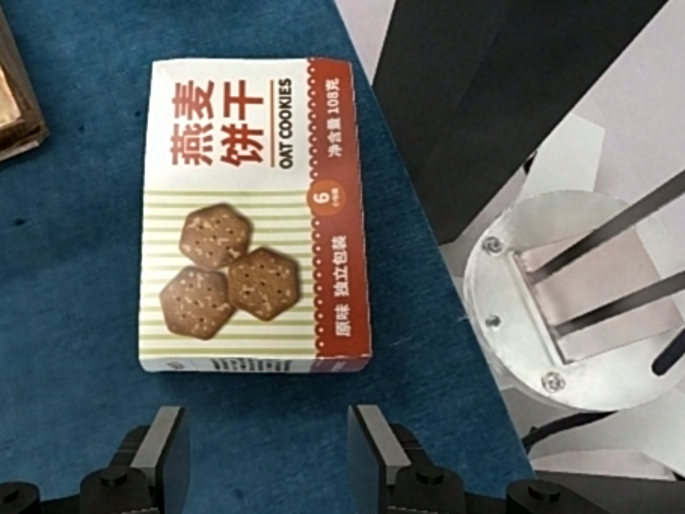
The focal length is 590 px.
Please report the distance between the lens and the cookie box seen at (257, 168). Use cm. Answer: 27.9 cm.
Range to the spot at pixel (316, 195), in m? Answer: 0.276 m.
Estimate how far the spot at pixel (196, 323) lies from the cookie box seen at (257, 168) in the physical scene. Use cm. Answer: 8.0 cm.
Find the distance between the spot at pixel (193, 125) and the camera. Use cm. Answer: 27.9 cm.
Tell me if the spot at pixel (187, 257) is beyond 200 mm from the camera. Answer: Yes.
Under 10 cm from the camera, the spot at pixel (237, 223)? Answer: No.
